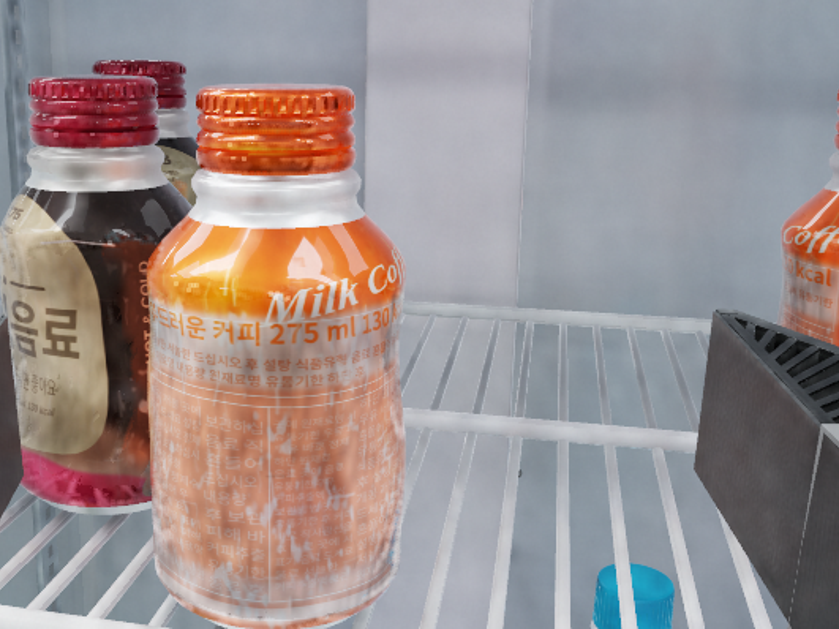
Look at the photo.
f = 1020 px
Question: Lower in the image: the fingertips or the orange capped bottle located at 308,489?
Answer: the orange capped bottle located at 308,489

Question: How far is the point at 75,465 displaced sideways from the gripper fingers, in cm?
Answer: left 8.0 centimetres

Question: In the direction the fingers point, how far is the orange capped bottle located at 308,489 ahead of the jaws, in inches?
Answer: 2.0 inches

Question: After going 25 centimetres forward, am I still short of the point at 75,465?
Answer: no

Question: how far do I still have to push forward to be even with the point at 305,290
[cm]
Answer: 5.5 centimetres

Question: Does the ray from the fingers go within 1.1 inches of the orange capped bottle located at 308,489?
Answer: no

